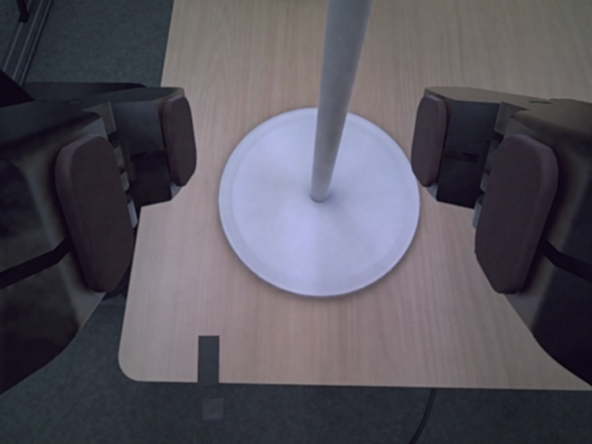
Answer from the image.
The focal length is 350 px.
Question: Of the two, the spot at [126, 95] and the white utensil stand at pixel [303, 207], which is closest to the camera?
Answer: The spot at [126, 95].

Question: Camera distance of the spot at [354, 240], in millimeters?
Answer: 347 millimeters.

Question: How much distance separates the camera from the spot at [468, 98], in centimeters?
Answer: 11 centimeters.

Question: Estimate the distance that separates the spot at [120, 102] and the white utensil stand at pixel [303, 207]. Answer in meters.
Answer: 0.26 meters.

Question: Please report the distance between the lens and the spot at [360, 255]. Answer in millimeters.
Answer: 343 millimeters.

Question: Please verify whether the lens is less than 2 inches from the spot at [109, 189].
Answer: No.

